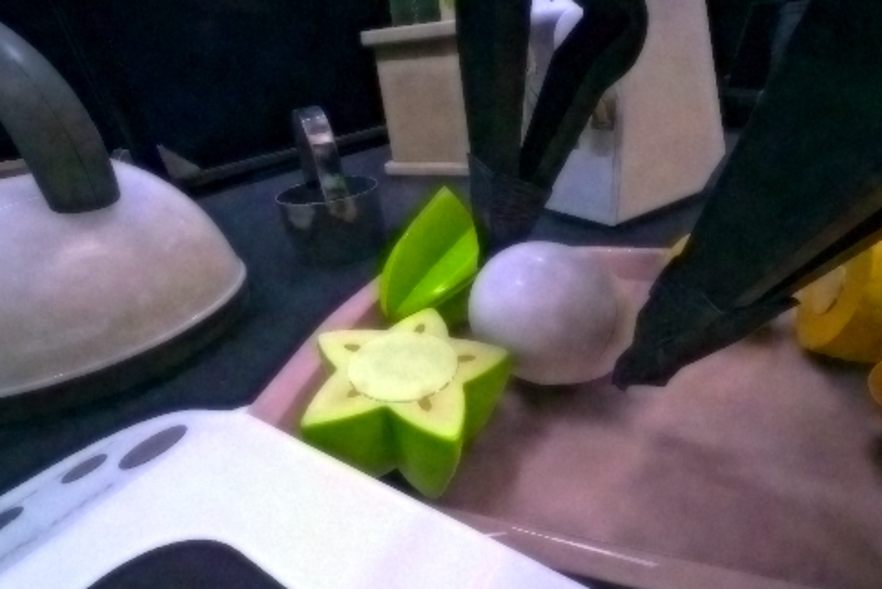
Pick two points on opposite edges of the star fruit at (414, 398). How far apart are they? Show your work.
Physical size ≈ 4.4 cm
Endpoints: (319, 350), (477, 430)
Apparent size = √((477 − 319)² + (430 − 350)²) = 177 px
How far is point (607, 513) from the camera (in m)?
0.099
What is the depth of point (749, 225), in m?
0.064
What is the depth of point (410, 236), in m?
0.153
